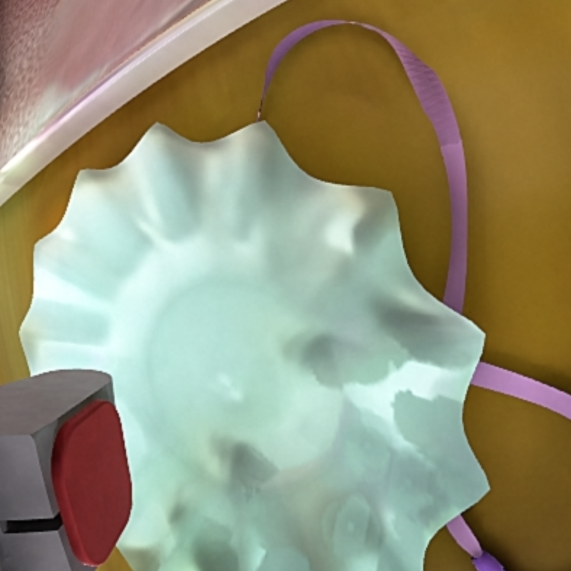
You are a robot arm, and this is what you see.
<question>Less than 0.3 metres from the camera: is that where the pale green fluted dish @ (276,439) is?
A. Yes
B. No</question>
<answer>A.</answer>
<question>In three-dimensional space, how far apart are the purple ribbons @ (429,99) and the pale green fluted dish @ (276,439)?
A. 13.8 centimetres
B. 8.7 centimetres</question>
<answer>A.</answer>
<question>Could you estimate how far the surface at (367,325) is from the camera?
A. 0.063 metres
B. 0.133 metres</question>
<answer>B.</answer>
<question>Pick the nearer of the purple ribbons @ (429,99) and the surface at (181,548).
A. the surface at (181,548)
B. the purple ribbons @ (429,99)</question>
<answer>B.</answer>
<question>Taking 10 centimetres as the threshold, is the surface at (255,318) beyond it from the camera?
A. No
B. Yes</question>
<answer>B.</answer>
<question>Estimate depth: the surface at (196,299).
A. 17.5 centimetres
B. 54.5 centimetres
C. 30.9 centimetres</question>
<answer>A.</answer>
